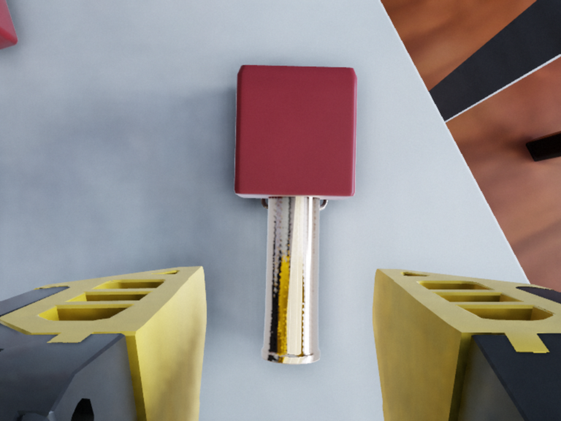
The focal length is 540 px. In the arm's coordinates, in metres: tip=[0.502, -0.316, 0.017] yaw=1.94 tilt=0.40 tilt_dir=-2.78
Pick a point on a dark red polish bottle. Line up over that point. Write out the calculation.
Dark red polish bottle: pixel (296, 118)
Where the gripper would land: (288, 291)
Offset right in the picture ≈ 0.001 m
Offset up in the picture ≈ 0.045 m
Picture right, in the arm's axes = (cos(yaw), sin(yaw)) = (cos(1.94), sin(1.94)) = (-0.361, 0.933)
Picture up, in the arm's axes = (-sin(yaw), cos(yaw)) = (-0.933, -0.361)
Move = offset right × picture right + offset up × picture up = 0.001 × (-0.361, 0.933) + 0.045 × (-0.933, -0.361) = (-0.042, -0.015) m
Goal = tip + move = (0.502, -0.316) + (-0.042, -0.015) = (0.460, -0.331) m
Distance to move = √((-0.042)² + (-0.015)²) = 0.045 m
Lined up to begin with (within 0.02 m)? 0.045 ≥ 0.02, so no
